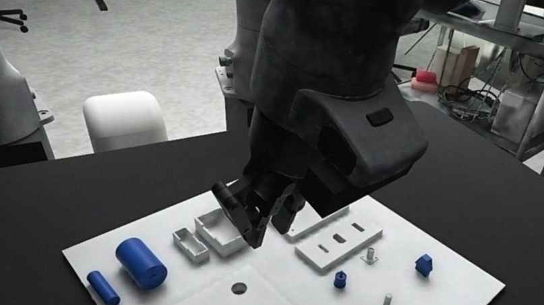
what depth is the cart at (x=454, y=106) at
(a) 296 centimetres (b) 830 centimetres (c) 496 centimetres (d) 177 centimetres
(d) 177 centimetres
How big is the large blue cylinder at (x=138, y=256) along its longest side?
(a) 4 centimetres (b) 7 centimetres
(b) 7 centimetres
How far away does the large blue cylinder at (x=138, y=256) sit from the point where this was shot?
(a) 26 centimetres (b) 15 centimetres (c) 8 centimetres (d) 47 centimetres
(d) 47 centimetres
